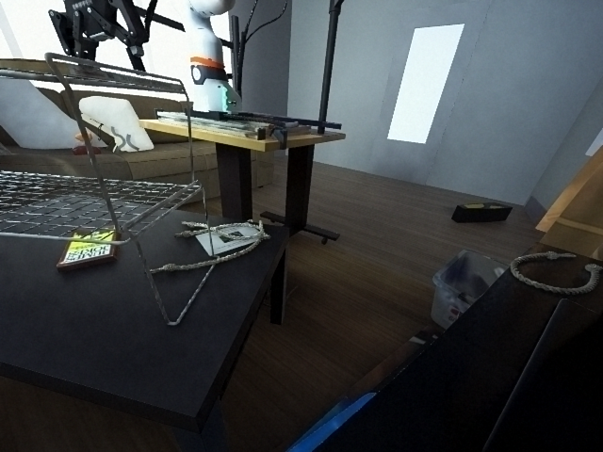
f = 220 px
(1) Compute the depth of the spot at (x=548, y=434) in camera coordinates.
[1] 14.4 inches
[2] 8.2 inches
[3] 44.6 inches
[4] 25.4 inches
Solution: 2
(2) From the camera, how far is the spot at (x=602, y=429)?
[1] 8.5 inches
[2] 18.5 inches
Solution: 1
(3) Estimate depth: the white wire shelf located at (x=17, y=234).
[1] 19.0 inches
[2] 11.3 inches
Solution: 2
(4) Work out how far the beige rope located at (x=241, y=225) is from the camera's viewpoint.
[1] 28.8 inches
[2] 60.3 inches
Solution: 1
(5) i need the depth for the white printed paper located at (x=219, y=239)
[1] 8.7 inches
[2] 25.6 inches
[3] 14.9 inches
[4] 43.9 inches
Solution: 2
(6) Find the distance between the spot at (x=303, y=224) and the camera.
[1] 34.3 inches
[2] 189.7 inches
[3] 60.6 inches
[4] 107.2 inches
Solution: 3
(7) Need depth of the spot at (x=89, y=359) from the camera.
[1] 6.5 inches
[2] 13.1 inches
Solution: 2
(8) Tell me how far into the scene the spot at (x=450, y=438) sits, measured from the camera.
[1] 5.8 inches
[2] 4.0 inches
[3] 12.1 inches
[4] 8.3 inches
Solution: 4
